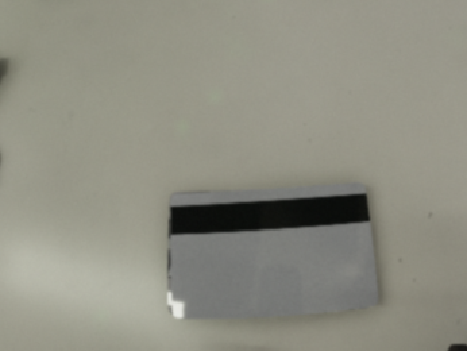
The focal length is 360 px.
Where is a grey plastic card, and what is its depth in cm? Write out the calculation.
Pixel: (294, 250)
Endpoints: (171, 259), (372, 245)
Apparent size = √((372 - 171)² + (259 - 245)²) = 201 px
Real size ≈ 8.5 cm
Distance = focal length · real size / apparent size = 360 · 8.5 / 201 = 15.2 cm
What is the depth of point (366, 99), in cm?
17.3
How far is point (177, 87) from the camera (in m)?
0.177
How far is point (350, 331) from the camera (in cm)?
13.7
